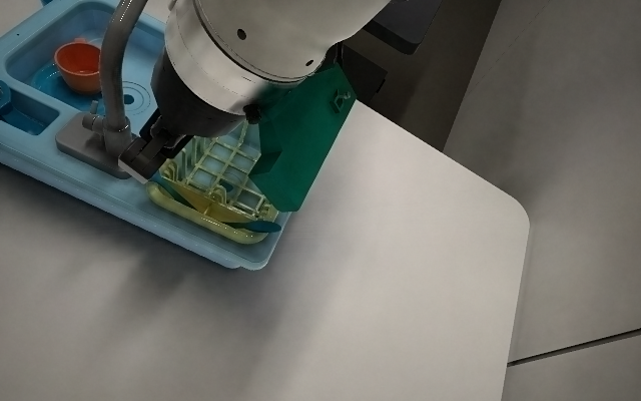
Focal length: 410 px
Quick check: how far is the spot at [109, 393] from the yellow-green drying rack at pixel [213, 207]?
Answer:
8.6 inches
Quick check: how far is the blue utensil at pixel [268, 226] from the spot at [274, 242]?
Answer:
1.0 inches
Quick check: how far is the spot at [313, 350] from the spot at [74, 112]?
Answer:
15.4 inches
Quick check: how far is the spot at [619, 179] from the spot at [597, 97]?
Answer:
11.0 inches
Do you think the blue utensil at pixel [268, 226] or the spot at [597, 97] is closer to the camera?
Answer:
the blue utensil at pixel [268, 226]
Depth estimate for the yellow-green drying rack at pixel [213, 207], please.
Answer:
18.2 inches
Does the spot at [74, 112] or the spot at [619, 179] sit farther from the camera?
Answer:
the spot at [619, 179]
